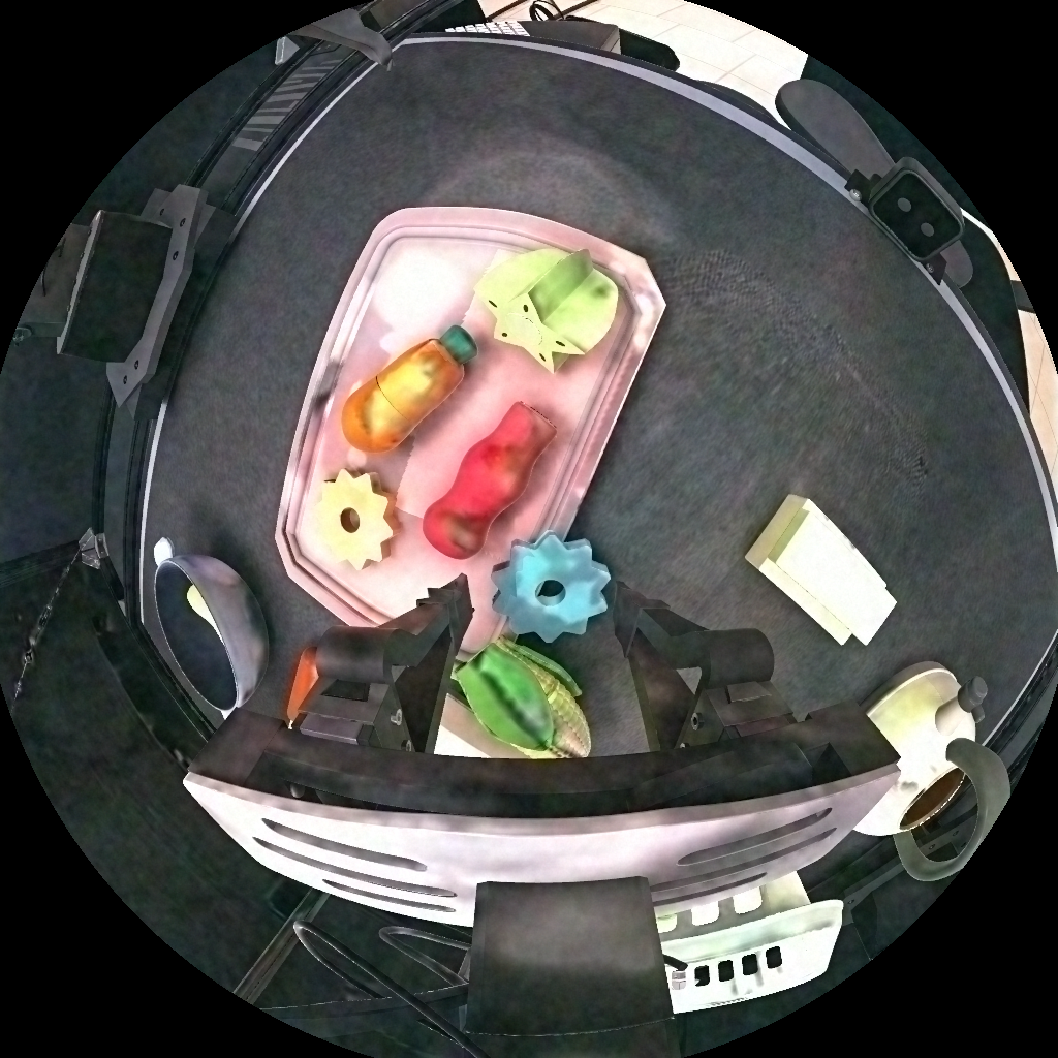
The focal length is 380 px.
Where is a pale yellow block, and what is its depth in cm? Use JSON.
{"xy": [846, 577], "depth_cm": 11.6}
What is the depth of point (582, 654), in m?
0.182
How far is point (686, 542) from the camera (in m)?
0.160
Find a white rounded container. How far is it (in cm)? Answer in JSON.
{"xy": [906, 720], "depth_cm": 11.5}
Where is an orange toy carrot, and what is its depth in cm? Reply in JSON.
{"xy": [400, 409], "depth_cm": 14.4}
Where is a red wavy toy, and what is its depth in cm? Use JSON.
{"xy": [457, 533], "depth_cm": 15.0}
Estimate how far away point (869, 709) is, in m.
0.142
